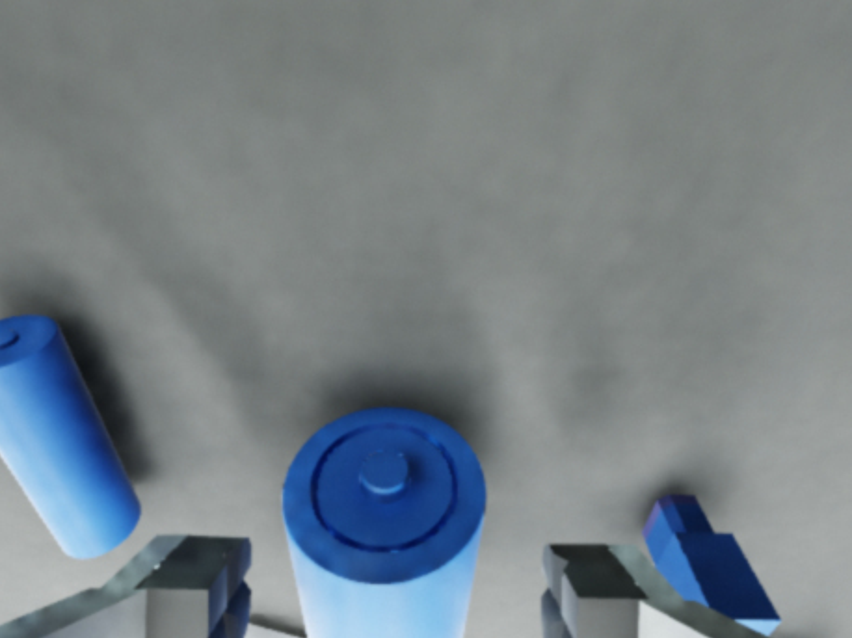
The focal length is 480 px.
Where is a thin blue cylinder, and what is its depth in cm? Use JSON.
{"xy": [92, 505], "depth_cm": 9.1}
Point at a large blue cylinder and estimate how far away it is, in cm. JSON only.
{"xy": [395, 577], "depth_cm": 6.7}
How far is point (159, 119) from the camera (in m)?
0.067
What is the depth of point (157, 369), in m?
0.092
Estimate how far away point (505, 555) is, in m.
0.126
